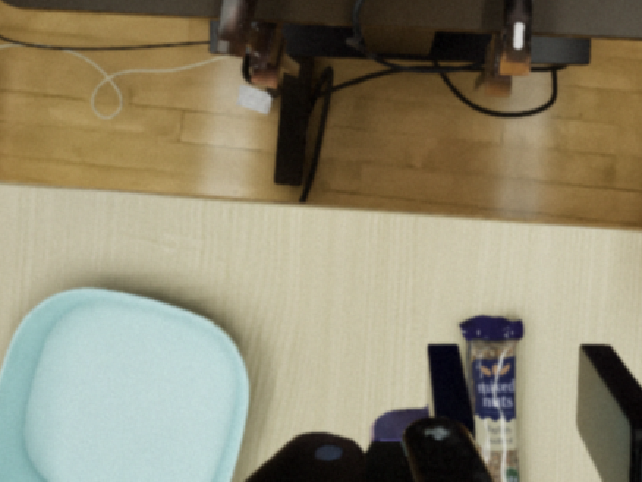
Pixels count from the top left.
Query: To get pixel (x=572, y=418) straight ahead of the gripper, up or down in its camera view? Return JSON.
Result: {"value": "down"}
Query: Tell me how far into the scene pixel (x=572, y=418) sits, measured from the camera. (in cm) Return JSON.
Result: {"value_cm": 54.9}
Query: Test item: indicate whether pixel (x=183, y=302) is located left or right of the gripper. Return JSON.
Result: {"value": "left"}
